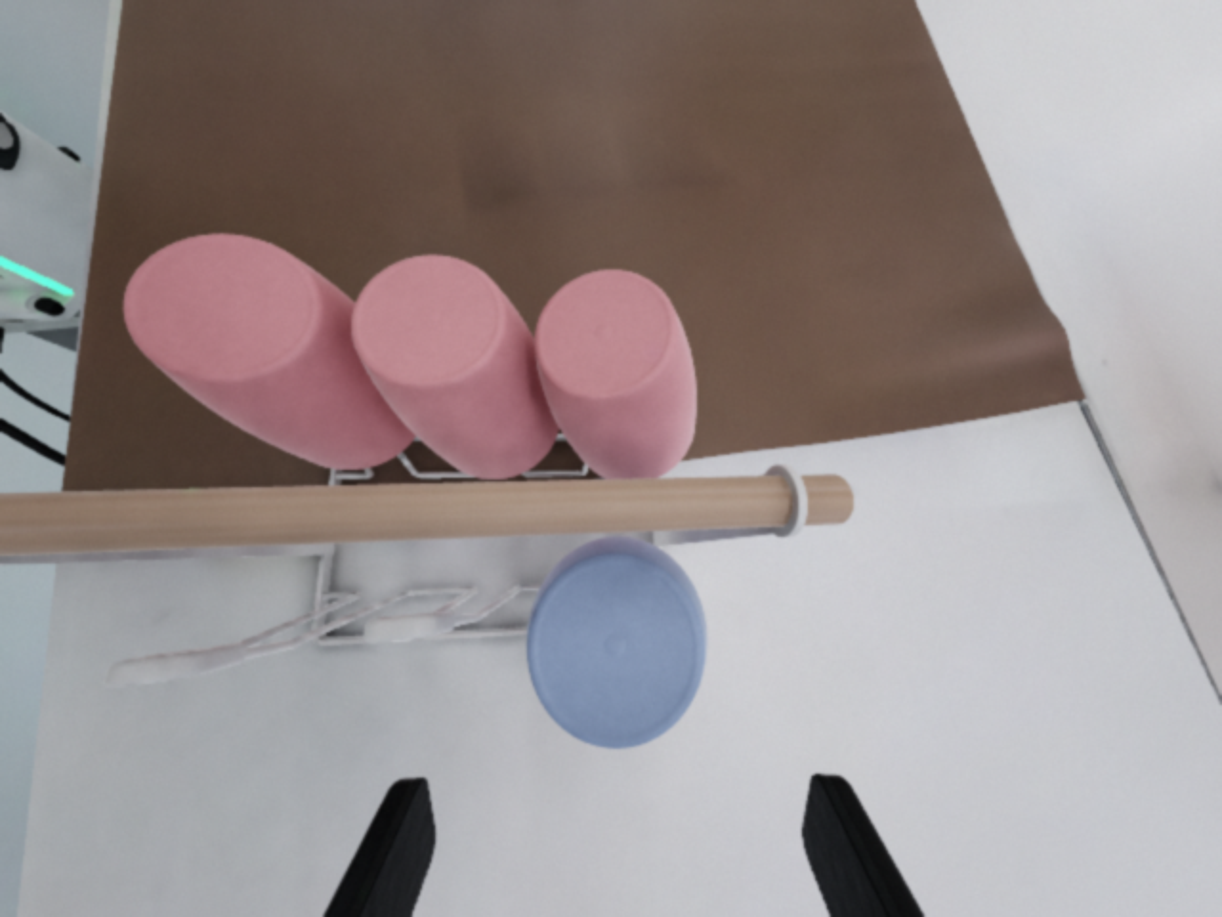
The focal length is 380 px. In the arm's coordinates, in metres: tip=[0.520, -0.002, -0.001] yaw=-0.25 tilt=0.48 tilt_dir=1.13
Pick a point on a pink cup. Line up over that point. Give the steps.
Pink cup: pixel (316, 396)
Where the gripper would land: (612, 727)
Error right in the image ≈ -0.108 m
Error up in the image ≈ 0.104 m
Image right, in the arm's axes = (cos(yaw), sin(yaw)) = (cos(-0.25), sin(-0.25)) = (0.969, -0.247)
Image up, in the arm's axes = (-sin(yaw), cos(yaw)) = (0.247, 0.969)
Move = error right × image right + error up × image up = -0.108 × (0.969, -0.247) + 0.104 × (0.247, 0.969) = (-0.079, 0.127) m
Goal = tip + move = (0.520, -0.002) + (-0.079, 0.127) = (0.441, 0.125) m
Length of the move = √((-0.079)² + 0.127²) = 0.150 m
Lined up already (within 0.02 m)? 0.150 ≥ 0.02, so no
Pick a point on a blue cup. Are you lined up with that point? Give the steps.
Blue cup: pixel (617, 650)
Where the gripper would land: (612, 727)
Error right in the image ≈ 0.002 m
Error up in the image ≈ 0.019 m
Image right, in the arm's axes = (cos(yaw), sin(yaw)) = (cos(-0.25), sin(-0.25)) = (0.969, -0.247)
Image up, in the arm's axes = (-sin(yaw), cos(yaw)) = (0.247, 0.969)
Move = error right × image right + error up × image up = 0.002 × (0.969, -0.247) + 0.019 × (0.247, 0.969) = (0.007, 0.018) m
Goal = tip + move = (0.520, -0.002) + (0.007, 0.018) = (0.527, 0.016) m
Length of the move = √(0.007² + 0.018²) = 0.019 m
Lined up (within 0.02 m)? 0.019 < 0.02, so yes
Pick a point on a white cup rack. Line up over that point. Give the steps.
White cup rack: pixel (783, 503)
Where the gripper would land: (612, 727)
Error right in the image ≈ 0.045 m
Error up in the image ≈ 0.061 m
Image right, in the arm's axes = (cos(yaw), sin(yaw)) = (cos(-0.25), sin(-0.25)) = (0.969, -0.247)
Image up, in the arm's axes = (-sin(yaw), cos(yaw)) = (0.247, 0.969)
Move = error right × image right + error up × image up = 0.045 × (0.969, -0.247) + 0.061 × (0.247, 0.969) = (0.059, 0.048) m
Goal = tip + move = (0.520, -0.002) + (0.059, 0.048) = (0.579, 0.046) m
Length of the move = √(0.059² + 0.048²) = 0.076 m
Lined up already (within 0.02 m)? 0.076 ≥ 0.02, so no
